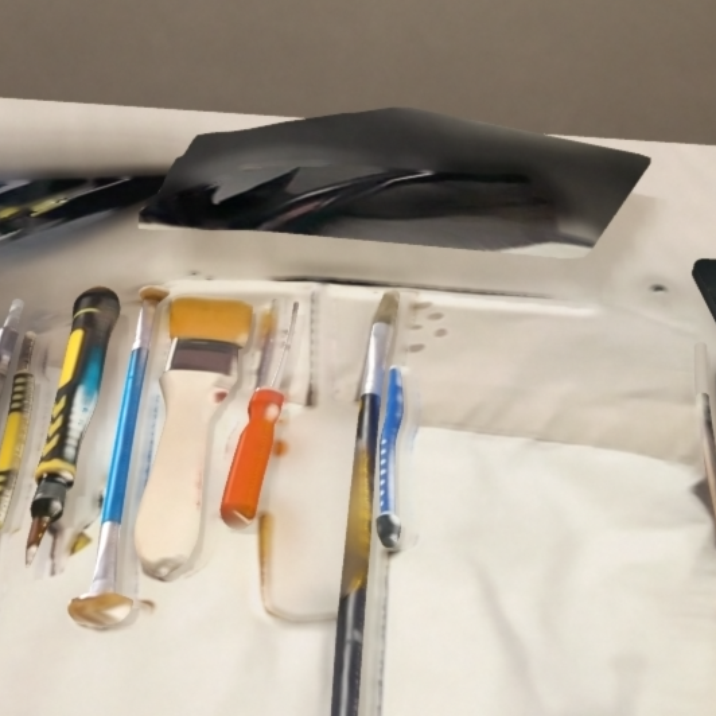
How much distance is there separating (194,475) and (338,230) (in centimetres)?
13.6

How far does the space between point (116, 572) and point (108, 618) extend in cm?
1.8

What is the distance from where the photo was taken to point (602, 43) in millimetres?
791

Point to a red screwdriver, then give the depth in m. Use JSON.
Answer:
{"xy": [241, 473], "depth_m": 0.406}

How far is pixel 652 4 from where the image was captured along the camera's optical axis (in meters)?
0.774

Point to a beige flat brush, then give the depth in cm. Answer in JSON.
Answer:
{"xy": [182, 444], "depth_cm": 42.1}

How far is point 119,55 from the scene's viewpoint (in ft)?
2.606

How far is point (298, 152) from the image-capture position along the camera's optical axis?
52.9 centimetres

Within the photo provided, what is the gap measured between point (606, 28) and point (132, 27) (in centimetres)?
31.8

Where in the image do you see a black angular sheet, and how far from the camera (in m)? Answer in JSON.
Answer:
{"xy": [466, 199], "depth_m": 0.511}

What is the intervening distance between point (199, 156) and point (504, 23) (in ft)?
1.091

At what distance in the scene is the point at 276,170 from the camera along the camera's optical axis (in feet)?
1.703

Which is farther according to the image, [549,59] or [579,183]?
[549,59]

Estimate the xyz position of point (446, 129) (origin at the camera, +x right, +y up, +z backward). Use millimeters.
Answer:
(43, 111, -567)

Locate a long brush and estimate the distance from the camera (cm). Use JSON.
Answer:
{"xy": [349, 623], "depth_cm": 36.2}

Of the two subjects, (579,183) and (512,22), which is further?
(512,22)

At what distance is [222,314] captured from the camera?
483 millimetres

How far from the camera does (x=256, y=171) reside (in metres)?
0.519

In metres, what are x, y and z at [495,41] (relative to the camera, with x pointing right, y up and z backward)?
(0.094, 0.216, -0.789)

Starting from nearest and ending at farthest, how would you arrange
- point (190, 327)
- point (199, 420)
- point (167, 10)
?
point (199, 420) → point (190, 327) → point (167, 10)

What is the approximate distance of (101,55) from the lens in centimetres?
79.4
